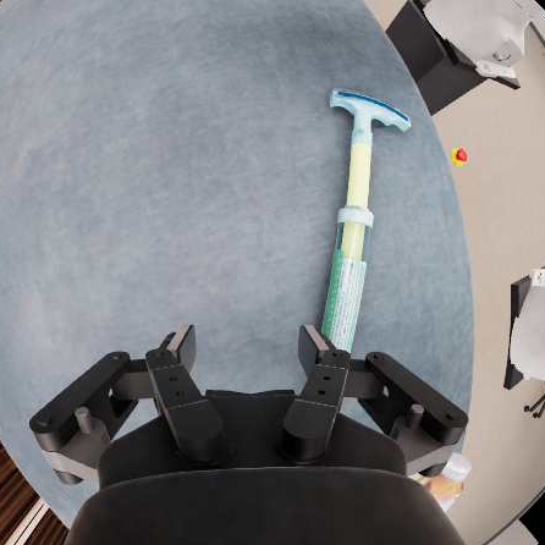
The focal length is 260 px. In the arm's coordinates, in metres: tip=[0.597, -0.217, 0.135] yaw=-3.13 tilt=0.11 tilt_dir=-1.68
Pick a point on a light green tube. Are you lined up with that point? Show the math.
Light green tube: at (347, 291)
Going straight down, the gripper lands at: (245, 315)
Gap right in the picture ≈ 0.079 m
Gap up in the picture ≈ 0.024 m
Picture right, in the arm's axes = (cos(yaw), sin(yaw)) = (cos(-3.13), sin(-3.13)) = (-1.000, -0.012)
Picture up, in the arm's axes = (-sin(yaw), cos(yaw)) = (0.012, -1.000)
Move = gap right · picture right + gap up · picture up = 0.079 · (-1.000, -0.012) + 0.024 · (0.012, -1.000) = (-0.079, -0.025) m
New position = tip + move = (0.597, -0.217) + (-0.079, -0.025) = (0.518, -0.242) m
Length of the move = √((-0.079)² + (-0.025)²) = 0.083 m
Lined up (within 0.02 m)? 0.083 ≥ 0.02, so no
